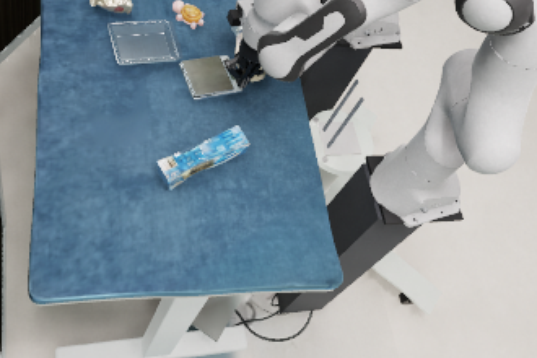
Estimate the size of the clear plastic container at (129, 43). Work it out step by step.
True size ≈ 15.2 cm
Opposite edges: (112, 44), (178, 39)
Size in pixels = sqrt((178 - 112)^2 + (44 - 39)^2) = 66 px
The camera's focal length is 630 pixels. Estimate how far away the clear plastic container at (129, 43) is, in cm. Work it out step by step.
Depth = focal length * true size / size in pixels = 630 * 15.2 / 66 = 145.1 cm
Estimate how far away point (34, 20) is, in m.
2.207
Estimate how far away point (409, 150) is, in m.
1.308
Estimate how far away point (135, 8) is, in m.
1.504
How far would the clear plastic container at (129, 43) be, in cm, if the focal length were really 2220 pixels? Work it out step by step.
Depth = focal length * true size / size in pixels = 2220 * 15.2 / 66 = 511.3 cm
